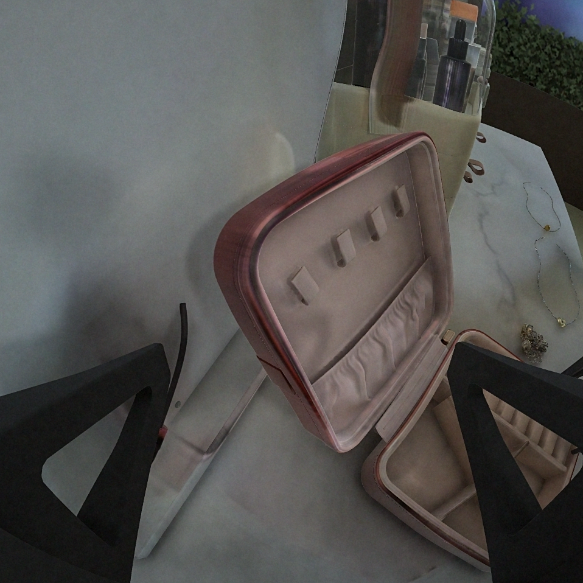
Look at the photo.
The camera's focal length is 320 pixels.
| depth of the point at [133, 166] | 10.5 cm. |
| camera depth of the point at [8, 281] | 7.3 cm. |
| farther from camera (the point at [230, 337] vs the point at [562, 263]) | The point at [562, 263]. |
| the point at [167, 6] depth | 7.8 cm. |
